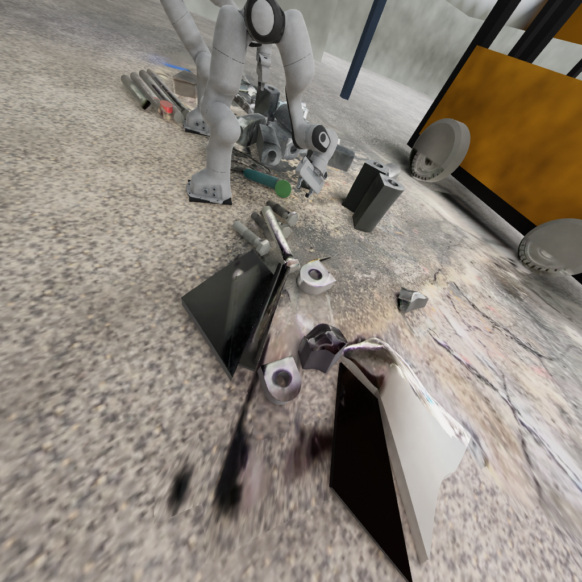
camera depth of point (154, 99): 1.459 m
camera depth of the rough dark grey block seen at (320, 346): 0.734 m
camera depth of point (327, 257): 1.102 m
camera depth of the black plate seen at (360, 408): 0.719 m
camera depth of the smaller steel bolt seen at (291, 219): 1.116 m
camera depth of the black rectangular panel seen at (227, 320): 0.696 m
